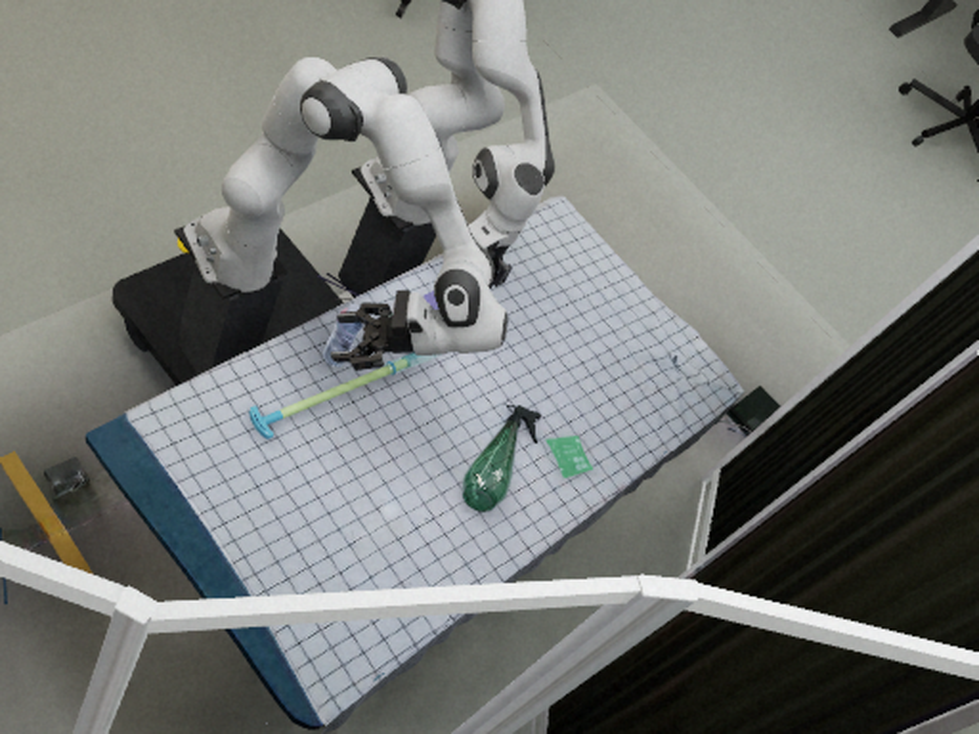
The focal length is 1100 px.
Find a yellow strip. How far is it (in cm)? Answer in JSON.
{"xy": [23, 476], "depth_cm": 275.3}
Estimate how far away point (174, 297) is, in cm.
304.2
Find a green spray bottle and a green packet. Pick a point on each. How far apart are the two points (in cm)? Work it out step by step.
Green spray bottle: at (480, 474), depth ~ 229.7 cm
Green packet: at (572, 450), depth ~ 252.0 cm
Offset across the image ~ 21.2 cm
Depth offset = 252.0 - 229.7 = 22.3 cm
Distance = sqrt(offset across the image**2 + depth offset**2) = sqrt(21.2**2 + 22.3**2) = 30.8 cm
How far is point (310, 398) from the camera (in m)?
2.333
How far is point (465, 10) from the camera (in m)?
2.336
